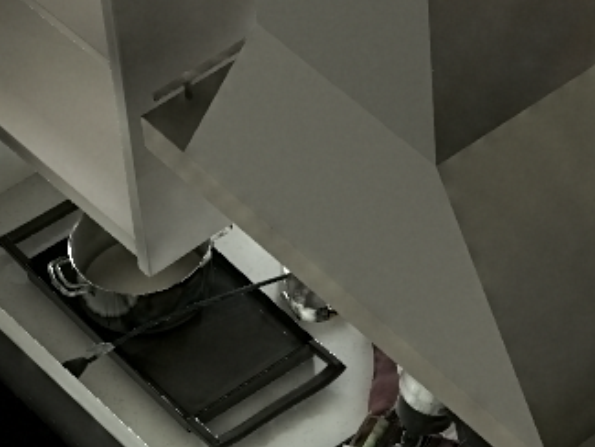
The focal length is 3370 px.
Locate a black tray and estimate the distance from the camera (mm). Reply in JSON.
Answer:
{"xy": [189, 376], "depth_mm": 4572}

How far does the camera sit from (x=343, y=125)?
338.6 cm

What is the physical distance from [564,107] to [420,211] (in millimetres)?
176

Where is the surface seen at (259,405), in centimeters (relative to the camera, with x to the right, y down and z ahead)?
(-5.2, 24.6, 454.9)

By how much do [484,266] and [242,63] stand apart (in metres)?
0.368

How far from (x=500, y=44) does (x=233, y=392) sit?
1389 millimetres

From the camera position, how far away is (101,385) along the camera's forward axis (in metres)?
4.592

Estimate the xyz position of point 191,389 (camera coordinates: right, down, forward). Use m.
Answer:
(-0.144, 0.224, 4.556)

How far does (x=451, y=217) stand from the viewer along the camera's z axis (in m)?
3.296

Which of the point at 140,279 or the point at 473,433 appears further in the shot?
the point at 140,279

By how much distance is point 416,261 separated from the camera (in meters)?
3.409

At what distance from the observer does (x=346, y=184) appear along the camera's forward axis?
11.313 ft

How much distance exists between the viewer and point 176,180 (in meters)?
3.973

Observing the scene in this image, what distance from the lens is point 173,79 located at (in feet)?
12.684

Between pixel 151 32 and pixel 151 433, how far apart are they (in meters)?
0.886

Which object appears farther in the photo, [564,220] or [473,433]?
[473,433]

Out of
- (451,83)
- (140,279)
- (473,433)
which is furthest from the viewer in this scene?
(140,279)

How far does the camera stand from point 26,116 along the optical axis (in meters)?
4.174
